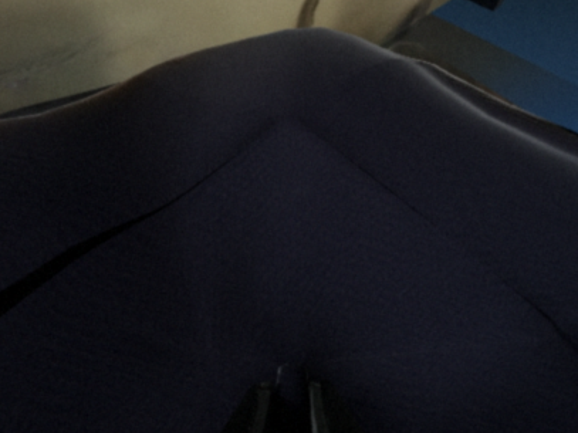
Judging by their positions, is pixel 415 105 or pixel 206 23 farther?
pixel 206 23

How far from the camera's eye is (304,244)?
0.409 ft

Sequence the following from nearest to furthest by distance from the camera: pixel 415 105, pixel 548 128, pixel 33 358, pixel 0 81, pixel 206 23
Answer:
pixel 33 358 → pixel 415 105 → pixel 548 128 → pixel 0 81 → pixel 206 23

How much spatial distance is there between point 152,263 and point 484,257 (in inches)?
4.87

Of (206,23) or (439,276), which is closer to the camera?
(439,276)

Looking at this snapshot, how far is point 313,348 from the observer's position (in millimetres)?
104

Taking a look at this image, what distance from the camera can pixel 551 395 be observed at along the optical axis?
0.124 m

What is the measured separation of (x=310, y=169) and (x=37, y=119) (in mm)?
136

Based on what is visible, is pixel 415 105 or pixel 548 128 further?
pixel 548 128

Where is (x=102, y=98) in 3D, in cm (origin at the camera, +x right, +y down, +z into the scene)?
(-10.7, -6.8, 19.6)

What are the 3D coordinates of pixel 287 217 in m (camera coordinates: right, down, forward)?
(0.000, 0.000, 0.129)

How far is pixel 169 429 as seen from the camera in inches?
3.76

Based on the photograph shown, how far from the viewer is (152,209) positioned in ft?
0.423

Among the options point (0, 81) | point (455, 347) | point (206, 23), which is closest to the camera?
point (455, 347)

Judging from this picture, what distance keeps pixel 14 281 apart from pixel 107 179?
49 mm

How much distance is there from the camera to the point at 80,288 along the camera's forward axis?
0.348ft

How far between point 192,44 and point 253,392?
1.122 meters

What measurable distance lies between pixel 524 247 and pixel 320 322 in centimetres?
9.1

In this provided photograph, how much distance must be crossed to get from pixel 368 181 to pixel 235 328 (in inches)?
3.07

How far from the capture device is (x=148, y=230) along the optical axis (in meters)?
0.122

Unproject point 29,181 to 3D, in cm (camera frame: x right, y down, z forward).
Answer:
(-9.7, -1.3, 12.8)

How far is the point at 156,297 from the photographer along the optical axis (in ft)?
0.362

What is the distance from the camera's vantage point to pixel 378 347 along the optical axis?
0.374 ft
